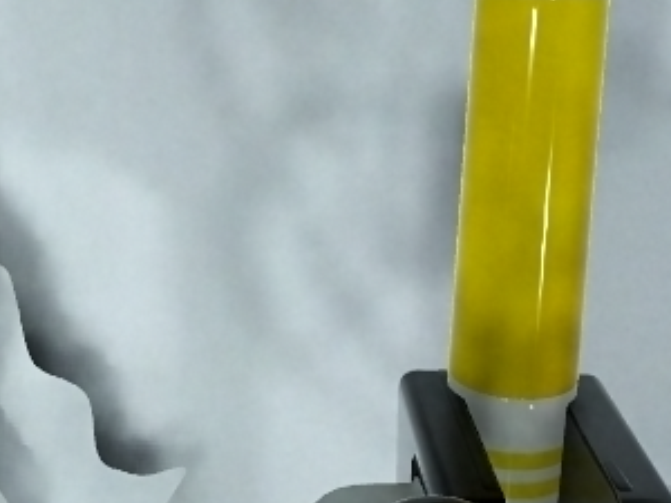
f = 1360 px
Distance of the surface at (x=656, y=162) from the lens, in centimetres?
about 24.1 cm

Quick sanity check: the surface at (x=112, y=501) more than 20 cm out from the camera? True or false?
true

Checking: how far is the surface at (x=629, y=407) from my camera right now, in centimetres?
about 25.4 cm

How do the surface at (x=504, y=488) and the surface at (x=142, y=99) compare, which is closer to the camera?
the surface at (x=504, y=488)

